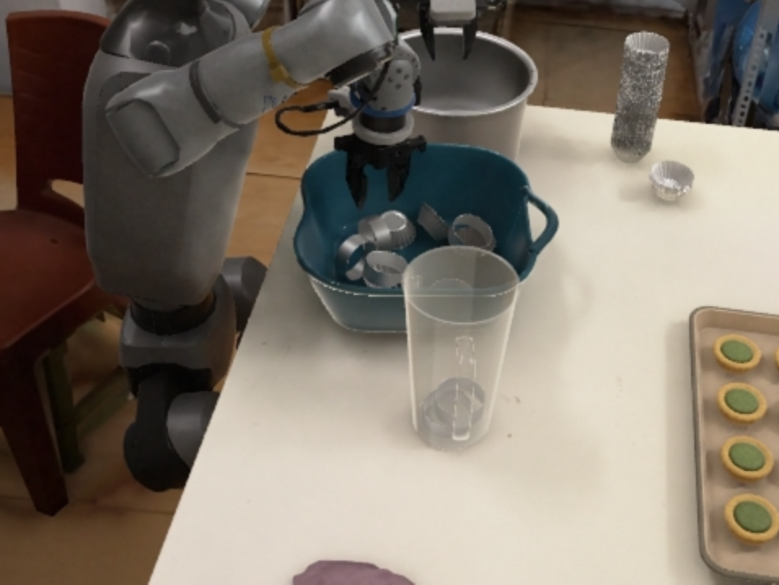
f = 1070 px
Input: Does the clear plastic jug stretch wider than 4 cm? (yes/no)
Output: Yes
Input: How long do you think the clear plastic jug is? [centimeters]
Output: About 19.1 cm
Input: The pastry ring at (354, 274) is how far from the clear plastic jug at (455, 341)? [centimeters]
Output: About 31.0 cm
Input: Between the pastry ring at (354, 274) and the clear plastic jug, which is at greater depth?
Output: The pastry ring
